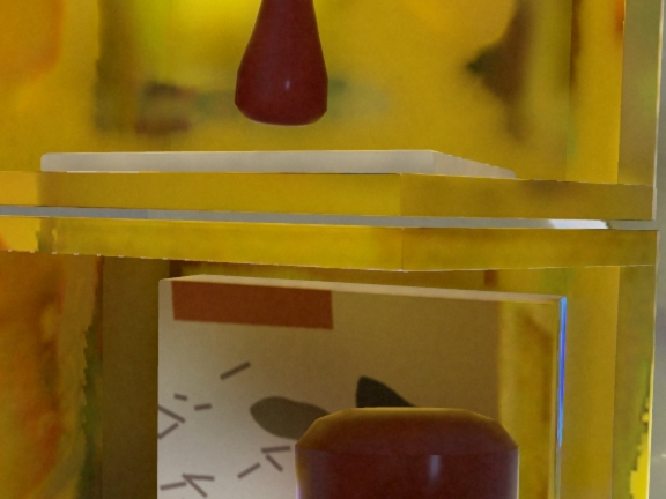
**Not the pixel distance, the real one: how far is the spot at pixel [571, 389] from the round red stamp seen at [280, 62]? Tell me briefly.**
0.117 meters

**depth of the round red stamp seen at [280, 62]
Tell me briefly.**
Roughly 0.210 meters from the viewpoint.

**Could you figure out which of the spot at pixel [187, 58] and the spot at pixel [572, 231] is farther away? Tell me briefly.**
Farther: the spot at pixel [187, 58]

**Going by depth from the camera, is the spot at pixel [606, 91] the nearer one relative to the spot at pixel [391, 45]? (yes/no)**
Yes

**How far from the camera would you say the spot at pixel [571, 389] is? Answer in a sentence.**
It's about 0.200 meters away.

